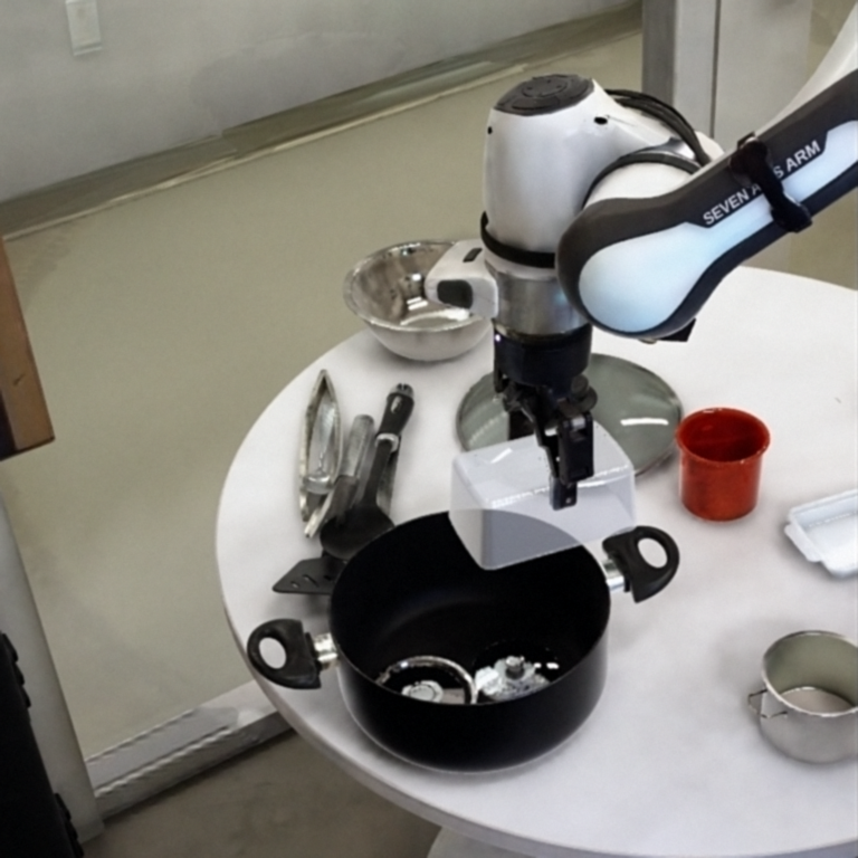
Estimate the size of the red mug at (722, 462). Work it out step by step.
Real size ≈ 11.6 cm
Edges: (722, 408), (722, 521)
Size in the image = 521 - 408 = 113 px
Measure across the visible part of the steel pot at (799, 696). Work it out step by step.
Real size ≈ 11.1 cm
Edges: (802, 631), (802, 763)
Size in the image = 763 - 631 = 132 px
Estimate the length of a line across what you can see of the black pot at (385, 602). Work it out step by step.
Real size ≈ 25.5 cm
Edges: (363, 545), (604, 687)
Size in the image = sqrt((604 - 363)^2 + (687 - 545)^2) = 280 px
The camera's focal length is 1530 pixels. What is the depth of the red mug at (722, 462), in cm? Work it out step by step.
Distance = focal length * real size / size in the image = 1530 * 11.6 / 113 = 157.1 cm
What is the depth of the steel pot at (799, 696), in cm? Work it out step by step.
Distance = focal length * real size / size in the image = 1530 * 11.1 / 132 = 128.7 cm
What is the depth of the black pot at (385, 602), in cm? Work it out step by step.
Distance = focal length * real size / size in the image = 1530 * 25.5 / 280 = 139.3 cm
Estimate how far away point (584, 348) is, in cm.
117.0
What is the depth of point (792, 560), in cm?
148.7
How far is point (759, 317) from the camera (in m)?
1.821
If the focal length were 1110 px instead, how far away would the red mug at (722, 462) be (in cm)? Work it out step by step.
Distance = focal length * real size / size in the image = 1110 * 11.6 / 113 = 113.9 cm
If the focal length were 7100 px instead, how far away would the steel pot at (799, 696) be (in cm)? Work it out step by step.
Distance = focal length * real size / size in the image = 7100 * 11.1 / 132 = 597.0 cm
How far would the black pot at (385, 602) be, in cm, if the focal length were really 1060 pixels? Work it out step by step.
Distance = focal length * real size / size in the image = 1060 * 25.5 / 280 = 96.5 cm
